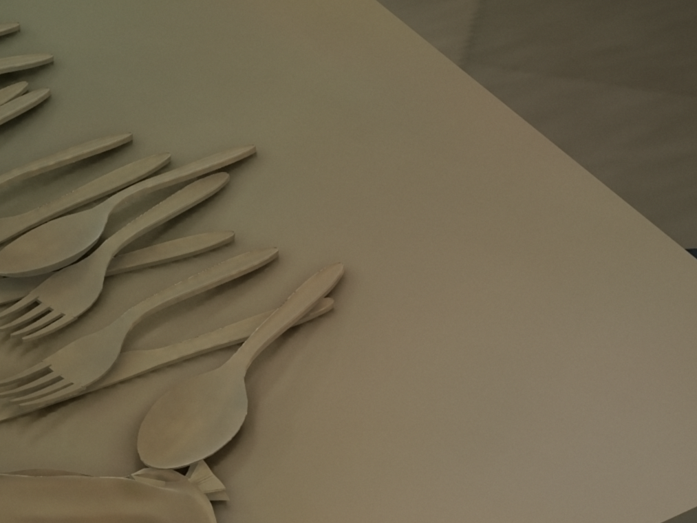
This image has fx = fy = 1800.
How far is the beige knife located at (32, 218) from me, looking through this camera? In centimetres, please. 77.9 centimeters
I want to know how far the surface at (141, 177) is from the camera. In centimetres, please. 80.9 centimeters
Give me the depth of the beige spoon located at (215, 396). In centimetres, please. 68.8 centimeters
